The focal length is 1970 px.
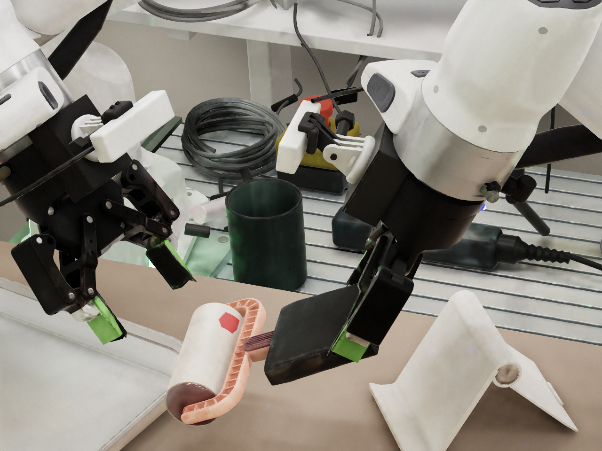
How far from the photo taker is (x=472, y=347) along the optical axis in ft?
5.14

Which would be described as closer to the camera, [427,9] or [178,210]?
[178,210]

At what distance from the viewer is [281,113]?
108.17 inches

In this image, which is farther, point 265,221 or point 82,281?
point 265,221

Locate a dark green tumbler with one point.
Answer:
(262, 253)

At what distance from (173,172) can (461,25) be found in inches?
31.91

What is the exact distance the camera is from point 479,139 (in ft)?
4.42

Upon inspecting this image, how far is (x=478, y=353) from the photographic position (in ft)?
5.11

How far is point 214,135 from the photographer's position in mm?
2347

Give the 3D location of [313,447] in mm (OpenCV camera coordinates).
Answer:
(10, 181, 1594)

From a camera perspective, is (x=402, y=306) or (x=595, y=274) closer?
(x=402, y=306)

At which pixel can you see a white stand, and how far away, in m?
[454, 339], 1.594 m

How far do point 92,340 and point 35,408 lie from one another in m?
0.10

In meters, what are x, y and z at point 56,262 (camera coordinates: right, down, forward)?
(-0.231, 0.035, 1.853)

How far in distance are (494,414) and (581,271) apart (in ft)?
1.53

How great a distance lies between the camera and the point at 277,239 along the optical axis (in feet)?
6.59

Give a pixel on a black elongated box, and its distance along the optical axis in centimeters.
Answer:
(487,243), 204.3 centimeters

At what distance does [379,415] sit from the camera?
64.04 inches

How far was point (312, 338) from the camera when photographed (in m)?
1.50

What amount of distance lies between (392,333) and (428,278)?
341 mm
